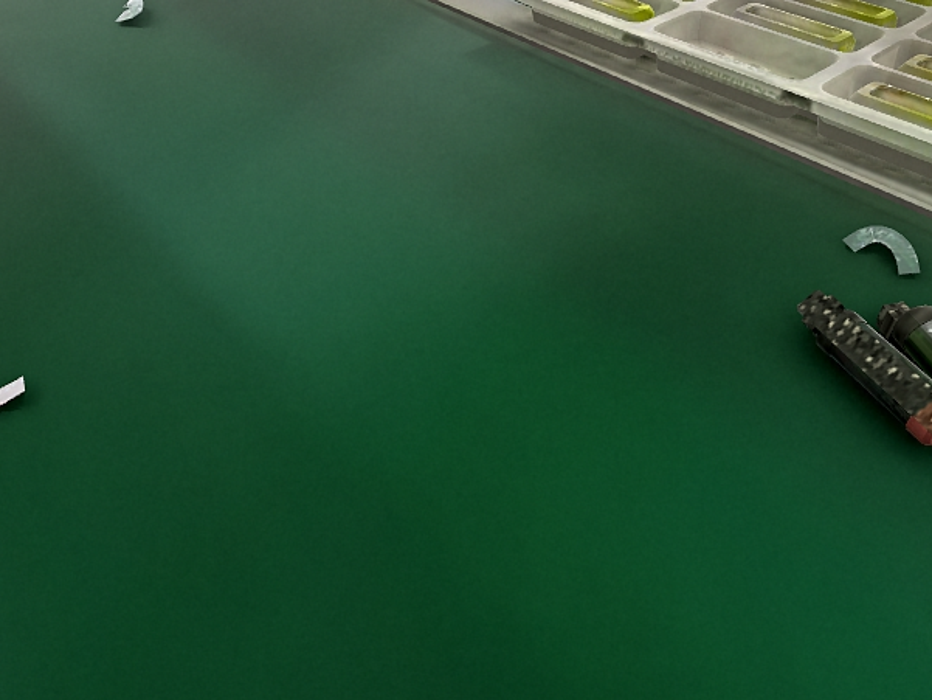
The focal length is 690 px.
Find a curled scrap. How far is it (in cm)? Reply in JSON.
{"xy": [898, 249], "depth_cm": 29.4}
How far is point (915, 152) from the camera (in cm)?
33.4
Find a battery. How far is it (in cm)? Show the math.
Pixel: (866, 356)
Opposite edges: (864, 387), (897, 350)
Apparent size = sqrt((897 - 864)**2 + (387 - 350)**2) = 50 px
Actual size ~ 1.6 cm
Depth = focal length * actual size / apparent size = 690 * 1.6 / 50 = 22.1 cm
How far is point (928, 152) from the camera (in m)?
0.315
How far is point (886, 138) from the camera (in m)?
0.326
